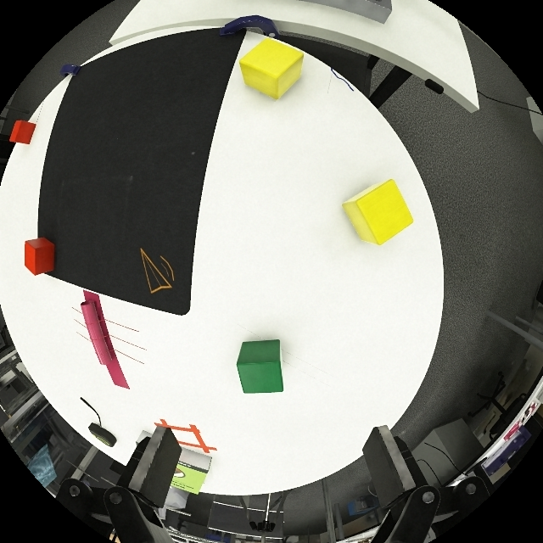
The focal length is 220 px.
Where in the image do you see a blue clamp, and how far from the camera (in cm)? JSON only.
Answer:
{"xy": [265, 28], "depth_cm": 15.7}

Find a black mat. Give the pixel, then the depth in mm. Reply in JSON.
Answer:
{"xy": [146, 149], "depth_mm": 211}

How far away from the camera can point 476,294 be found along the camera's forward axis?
40.78 inches

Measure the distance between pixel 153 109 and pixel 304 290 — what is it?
30.9 centimetres

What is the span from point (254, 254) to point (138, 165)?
192mm

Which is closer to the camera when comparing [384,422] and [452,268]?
[384,422]

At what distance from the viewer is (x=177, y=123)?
0.669ft

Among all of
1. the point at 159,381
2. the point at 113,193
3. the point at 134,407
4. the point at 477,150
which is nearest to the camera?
the point at 113,193

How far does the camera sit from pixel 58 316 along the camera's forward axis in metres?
0.28

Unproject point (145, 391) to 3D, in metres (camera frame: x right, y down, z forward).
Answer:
(-0.228, 0.217, 0.303)

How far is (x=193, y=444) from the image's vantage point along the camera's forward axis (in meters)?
0.34

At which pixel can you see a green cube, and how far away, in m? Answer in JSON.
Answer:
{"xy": [251, 363], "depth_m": 0.220}

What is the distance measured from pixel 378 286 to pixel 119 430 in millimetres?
673

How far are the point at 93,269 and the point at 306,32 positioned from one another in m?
0.49

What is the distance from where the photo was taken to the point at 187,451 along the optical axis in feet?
1.10

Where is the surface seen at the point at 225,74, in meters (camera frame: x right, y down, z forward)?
(-0.058, -0.248, 0.187)

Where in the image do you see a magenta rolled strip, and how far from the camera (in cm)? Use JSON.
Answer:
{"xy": [107, 358], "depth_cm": 27.0}

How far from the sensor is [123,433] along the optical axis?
1.170 ft

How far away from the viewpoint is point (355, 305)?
9.94 inches

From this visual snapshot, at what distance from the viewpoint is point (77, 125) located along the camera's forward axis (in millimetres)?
195

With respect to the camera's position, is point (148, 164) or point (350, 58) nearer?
point (148, 164)

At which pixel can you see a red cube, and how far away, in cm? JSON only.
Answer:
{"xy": [36, 265], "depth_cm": 20.4}
